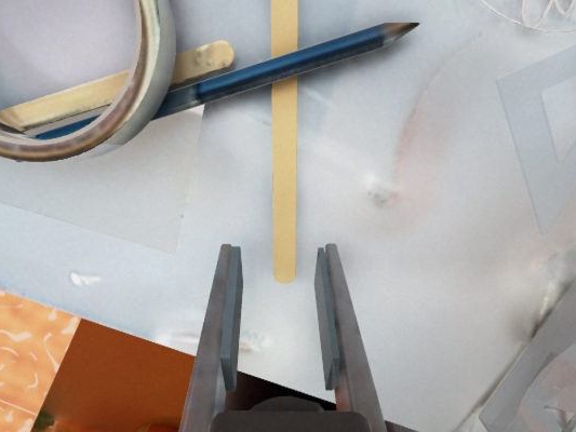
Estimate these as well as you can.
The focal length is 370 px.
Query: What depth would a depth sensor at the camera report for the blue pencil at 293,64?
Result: About 12.9 cm from the camera.
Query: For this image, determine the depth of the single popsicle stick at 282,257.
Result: Roughly 16.0 cm.
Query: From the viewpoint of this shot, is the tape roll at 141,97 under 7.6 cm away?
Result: no
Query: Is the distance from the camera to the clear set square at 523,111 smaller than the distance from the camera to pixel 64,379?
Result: yes
